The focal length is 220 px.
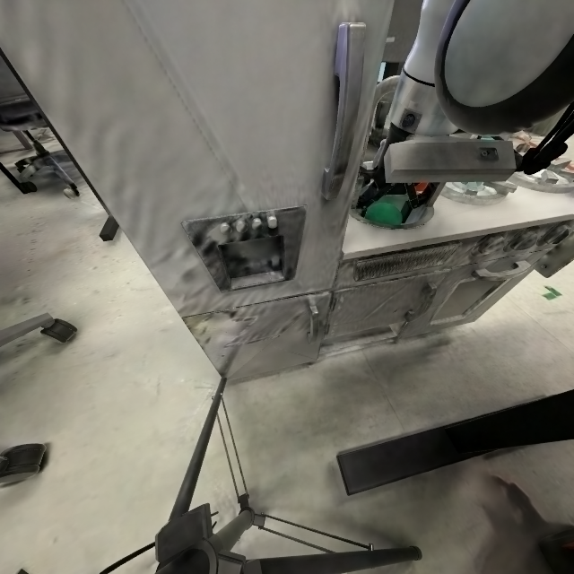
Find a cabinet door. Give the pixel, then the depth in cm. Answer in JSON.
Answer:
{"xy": [351, 306], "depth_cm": 44.9}

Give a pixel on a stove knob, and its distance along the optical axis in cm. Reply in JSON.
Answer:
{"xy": [492, 245], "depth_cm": 39.3}

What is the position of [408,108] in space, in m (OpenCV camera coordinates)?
(0.140, -0.204, 0.258)

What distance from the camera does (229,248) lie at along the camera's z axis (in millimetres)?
305

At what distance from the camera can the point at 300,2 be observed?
0.15 m

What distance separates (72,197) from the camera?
1392mm

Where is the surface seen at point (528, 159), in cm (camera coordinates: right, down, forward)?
(26.2, -13.8, 24.3)

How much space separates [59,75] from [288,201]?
0.19 m

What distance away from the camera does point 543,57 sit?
0.396 ft

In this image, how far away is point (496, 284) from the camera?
1.785 ft

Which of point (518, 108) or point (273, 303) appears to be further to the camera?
point (273, 303)

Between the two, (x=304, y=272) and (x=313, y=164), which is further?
(x=304, y=272)

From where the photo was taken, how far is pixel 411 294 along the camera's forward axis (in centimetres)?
47.0

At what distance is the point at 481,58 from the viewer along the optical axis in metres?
0.14

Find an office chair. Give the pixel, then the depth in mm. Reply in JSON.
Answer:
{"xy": [12, 464], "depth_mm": 486}

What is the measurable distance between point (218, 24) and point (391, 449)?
712 millimetres

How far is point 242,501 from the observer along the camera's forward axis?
17.28 inches

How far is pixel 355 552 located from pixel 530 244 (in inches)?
22.04

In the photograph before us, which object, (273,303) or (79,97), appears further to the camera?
(273,303)

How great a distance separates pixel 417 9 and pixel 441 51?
131.9 cm
